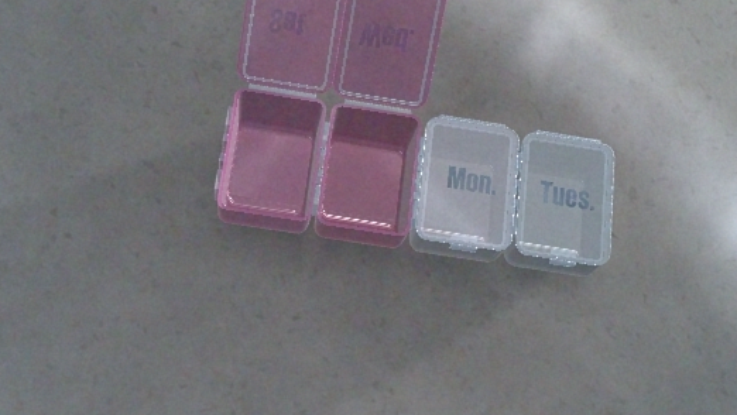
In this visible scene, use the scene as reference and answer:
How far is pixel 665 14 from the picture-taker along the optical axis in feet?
1.280

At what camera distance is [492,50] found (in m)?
0.377

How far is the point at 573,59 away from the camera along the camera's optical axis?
14.94 inches

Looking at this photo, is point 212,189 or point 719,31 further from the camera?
point 719,31

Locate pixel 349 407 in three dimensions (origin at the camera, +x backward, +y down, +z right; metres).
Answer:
(-0.331, 0.058, -0.005)

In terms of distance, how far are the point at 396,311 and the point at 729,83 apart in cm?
14.0

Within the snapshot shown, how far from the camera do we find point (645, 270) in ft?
1.172

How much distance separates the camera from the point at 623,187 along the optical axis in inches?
14.41

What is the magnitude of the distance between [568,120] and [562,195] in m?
0.044

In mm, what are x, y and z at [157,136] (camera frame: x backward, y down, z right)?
(-351, -22, -64)

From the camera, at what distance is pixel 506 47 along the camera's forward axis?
0.378 meters

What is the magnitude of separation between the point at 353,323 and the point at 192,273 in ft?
0.163

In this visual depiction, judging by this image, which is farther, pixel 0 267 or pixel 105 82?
pixel 105 82

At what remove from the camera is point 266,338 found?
334 millimetres

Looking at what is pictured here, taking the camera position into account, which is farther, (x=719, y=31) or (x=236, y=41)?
(x=719, y=31)

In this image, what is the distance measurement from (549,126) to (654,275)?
0.058 metres

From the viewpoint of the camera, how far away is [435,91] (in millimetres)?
369
